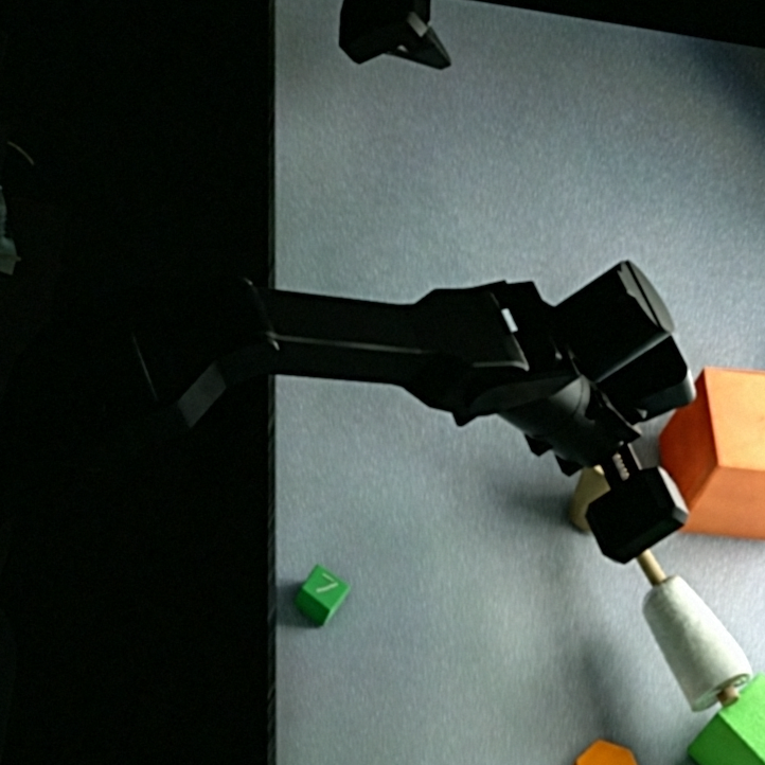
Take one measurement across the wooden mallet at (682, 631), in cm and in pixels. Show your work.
Actual size ≈ 4.7 cm
Opposite edges: (657, 645), (713, 615)
Size in the image = √((713 − 657)² + (645 − 615)²) = 64 px
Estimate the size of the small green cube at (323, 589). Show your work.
Actual size ≈ 3.5 cm
Opposite edges: (307, 614), (334, 575)
Size in the image = √((334 − 307)² + (614 − 575)²) = 47 px
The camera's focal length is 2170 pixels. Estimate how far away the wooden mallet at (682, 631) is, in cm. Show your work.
Distance = focal length × actual size ÷ size in the image = 2170 × 4.7 ÷ 64 = 159.4 cm
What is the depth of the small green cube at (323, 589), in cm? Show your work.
Distance = focal length × actual size ÷ size in the image = 2170 × 3.5 ÷ 47 = 161.6 cm
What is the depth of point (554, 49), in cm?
205.4
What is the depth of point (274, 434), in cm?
168.1
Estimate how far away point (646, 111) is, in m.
2.043
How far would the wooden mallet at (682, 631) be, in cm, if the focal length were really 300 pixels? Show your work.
Distance = focal length × actual size ÷ size in the image = 300 × 4.7 ÷ 64 = 22.0 cm
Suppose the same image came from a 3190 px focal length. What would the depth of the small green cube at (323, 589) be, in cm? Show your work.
Distance = focal length × actual size ÷ size in the image = 3190 × 3.5 ÷ 47 = 237.6 cm
